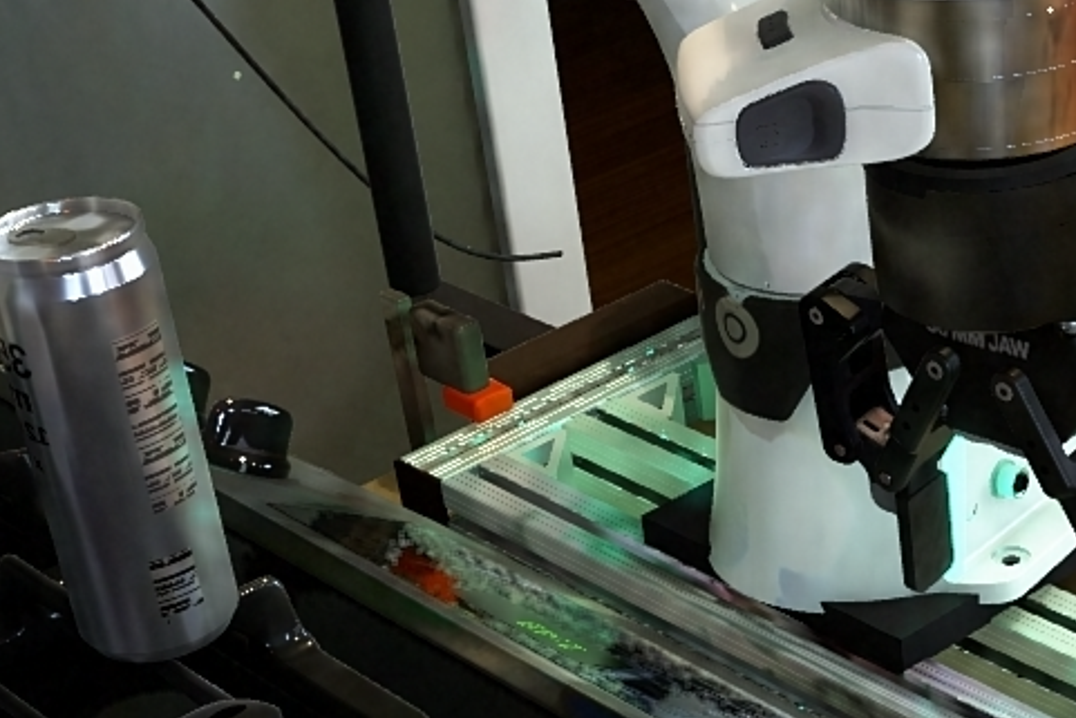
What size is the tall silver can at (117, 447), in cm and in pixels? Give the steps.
True span ~ 16.0 cm
Edge pixels: (50, 201), (174, 657)
Span in the image = sqrt((174 - 50)**2 + (657 - 201)**2) = 473 px
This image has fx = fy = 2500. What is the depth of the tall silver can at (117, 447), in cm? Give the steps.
Distance from the camera = focal length * true span / span in the image = 2500 * 16.0 / 473 = 84.6 cm
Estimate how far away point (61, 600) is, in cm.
93.1
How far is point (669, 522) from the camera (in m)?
1.14
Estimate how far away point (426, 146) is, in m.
1.77
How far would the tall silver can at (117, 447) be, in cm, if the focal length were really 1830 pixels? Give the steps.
Distance from the camera = focal length * true span / span in the image = 1830 * 16.0 / 473 = 61.9 cm
